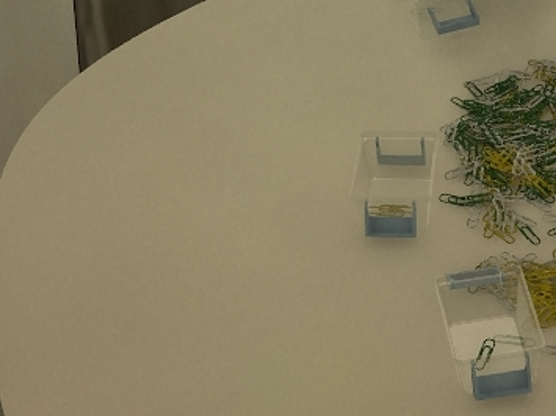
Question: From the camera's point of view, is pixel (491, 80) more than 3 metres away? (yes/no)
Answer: No

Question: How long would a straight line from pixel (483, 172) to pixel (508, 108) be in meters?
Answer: 0.086 metres

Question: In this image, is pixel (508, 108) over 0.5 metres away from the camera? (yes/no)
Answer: Yes

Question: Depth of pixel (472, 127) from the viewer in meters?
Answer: 1.152 metres

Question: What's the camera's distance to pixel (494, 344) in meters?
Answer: 0.962 metres

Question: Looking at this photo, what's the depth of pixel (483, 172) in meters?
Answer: 1.103 metres

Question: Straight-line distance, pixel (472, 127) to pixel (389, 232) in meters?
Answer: 0.149 metres

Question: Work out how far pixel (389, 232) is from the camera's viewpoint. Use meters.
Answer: 1.053 metres

